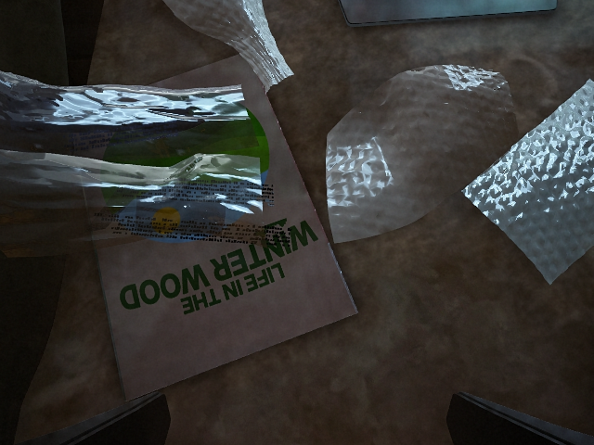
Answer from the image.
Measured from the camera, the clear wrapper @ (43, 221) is 24.2 centimetres away.
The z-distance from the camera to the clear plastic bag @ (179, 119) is 27.7 centimetres.
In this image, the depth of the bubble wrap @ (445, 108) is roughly 27.3 centimetres.
